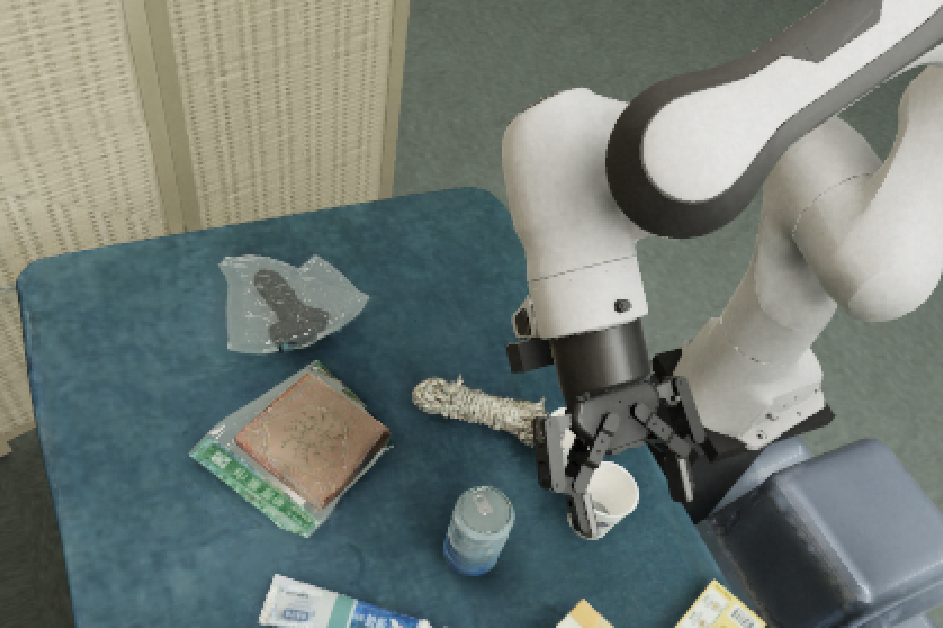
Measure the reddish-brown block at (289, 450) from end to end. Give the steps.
Physical size ≈ 18.6 cm
Edge pixels: (245, 498), (348, 388)
Size in the image = √((348 - 245)² + (498 - 388)²) = 151 px
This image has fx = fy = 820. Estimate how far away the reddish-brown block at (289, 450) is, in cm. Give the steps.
Distance = focal length × physical size / size in the image = 820 × 18.6 / 151 = 101.0 cm
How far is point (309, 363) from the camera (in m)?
1.079
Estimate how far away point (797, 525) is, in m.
1.045
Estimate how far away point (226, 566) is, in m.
0.909
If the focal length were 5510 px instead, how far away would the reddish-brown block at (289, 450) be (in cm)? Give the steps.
Distance = focal length × physical size / size in the image = 5510 × 18.6 / 151 = 678.7 cm
